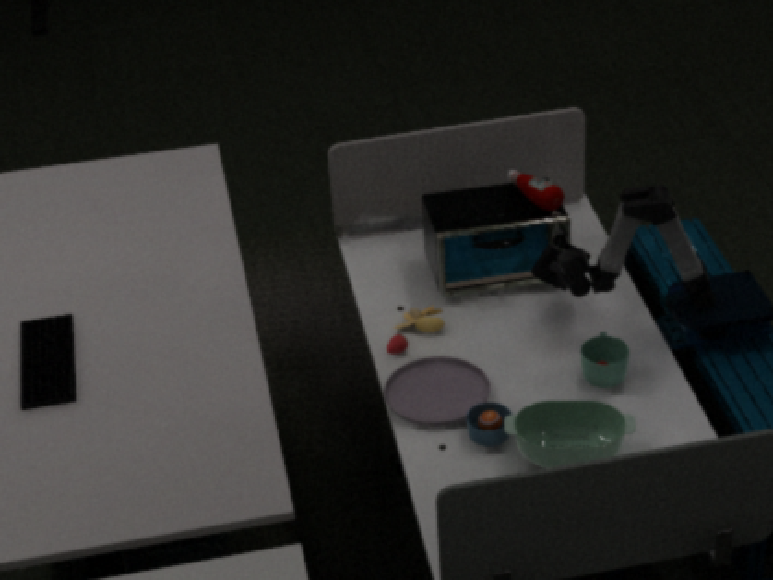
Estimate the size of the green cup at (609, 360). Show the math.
True span ~ 12.0 cm
Edge pixels: (581, 360), (629, 360)
Span in pixels = 629 - 581 = 48 px
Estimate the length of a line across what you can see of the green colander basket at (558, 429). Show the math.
True span ~ 27.6 cm
Edge pixels: (515, 434), (625, 434)
Span in pixels = 625 - 515 = 110 px
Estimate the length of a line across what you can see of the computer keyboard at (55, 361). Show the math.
True span ~ 13.3 cm
Edge pixels: (20, 363), (75, 360)
Span in pixels = sqrt((75 - 20)**2 + (363 - 360)**2) = 55 px
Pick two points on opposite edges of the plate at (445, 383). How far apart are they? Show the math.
True span ~ 27.2 cm
Edge pixels: (383, 391), (490, 391)
Span in pixels = 490 - 383 = 107 px
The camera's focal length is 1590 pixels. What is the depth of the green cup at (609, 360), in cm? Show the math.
Depth = focal length * true span / span in pixels = 1590 * 12.0 / 48 = 397.5 cm
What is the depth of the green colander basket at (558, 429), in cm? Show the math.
Depth = focal length * true span / span in pixels = 1590 * 27.6 / 110 = 398.9 cm
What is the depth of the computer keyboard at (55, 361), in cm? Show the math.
Depth = focal length * true span / span in pixels = 1590 * 13.3 / 55 = 384.5 cm
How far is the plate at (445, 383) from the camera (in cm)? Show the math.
Depth = focal length * true span / span in pixels = 1590 * 27.2 / 107 = 404.2 cm
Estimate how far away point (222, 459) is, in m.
3.625
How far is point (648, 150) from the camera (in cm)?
618.5
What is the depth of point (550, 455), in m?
3.723
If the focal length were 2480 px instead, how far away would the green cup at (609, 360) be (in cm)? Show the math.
Depth = focal length * true span / span in pixels = 2480 * 12.0 / 48 = 620.0 cm
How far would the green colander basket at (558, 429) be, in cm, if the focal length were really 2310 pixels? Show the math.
Depth = focal length * true span / span in pixels = 2310 * 27.6 / 110 = 579.6 cm
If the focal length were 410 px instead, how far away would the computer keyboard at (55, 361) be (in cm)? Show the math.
Depth = focal length * true span / span in pixels = 410 * 13.3 / 55 = 99.1 cm
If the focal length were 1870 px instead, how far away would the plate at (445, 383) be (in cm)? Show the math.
Depth = focal length * true span / span in pixels = 1870 * 27.2 / 107 = 475.4 cm
